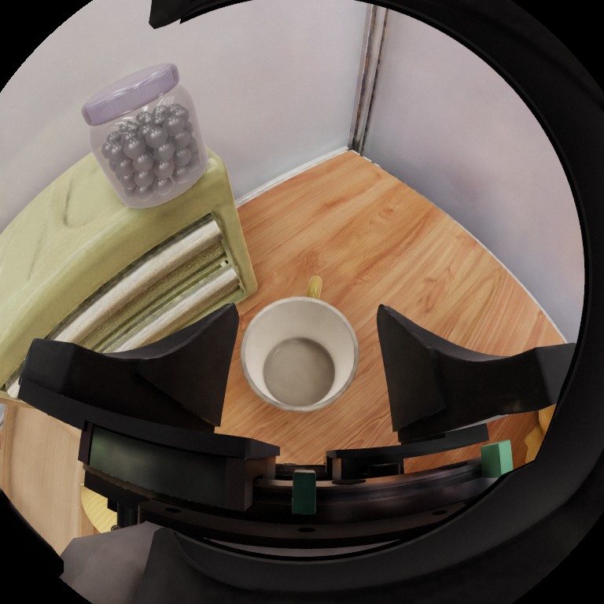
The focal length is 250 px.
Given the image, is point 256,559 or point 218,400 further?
point 218,400

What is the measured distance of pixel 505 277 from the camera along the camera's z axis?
307 mm

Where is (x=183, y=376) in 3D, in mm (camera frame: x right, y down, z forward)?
(-44, 27, 84)

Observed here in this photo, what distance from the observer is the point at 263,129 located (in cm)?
31.9

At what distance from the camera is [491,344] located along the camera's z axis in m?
0.262

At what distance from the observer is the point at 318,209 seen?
0.344 meters

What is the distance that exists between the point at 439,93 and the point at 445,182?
0.539ft

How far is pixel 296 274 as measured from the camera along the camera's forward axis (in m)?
0.298

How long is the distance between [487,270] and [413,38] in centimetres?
39.2

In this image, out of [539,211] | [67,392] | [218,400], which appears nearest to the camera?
[67,392]

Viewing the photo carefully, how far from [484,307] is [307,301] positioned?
0.268 metres

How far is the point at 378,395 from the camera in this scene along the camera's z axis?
0.240 meters

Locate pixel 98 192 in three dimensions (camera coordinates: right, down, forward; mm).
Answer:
(-138, -74, 121)

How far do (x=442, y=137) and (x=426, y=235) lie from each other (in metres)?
0.190

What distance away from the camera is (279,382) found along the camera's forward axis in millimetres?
239

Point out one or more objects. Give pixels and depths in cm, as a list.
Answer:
- small jar (136,164): 8.4 cm
- mug (281,370): 24.4 cm

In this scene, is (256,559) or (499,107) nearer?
(256,559)

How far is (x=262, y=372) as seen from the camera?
23.4 centimetres
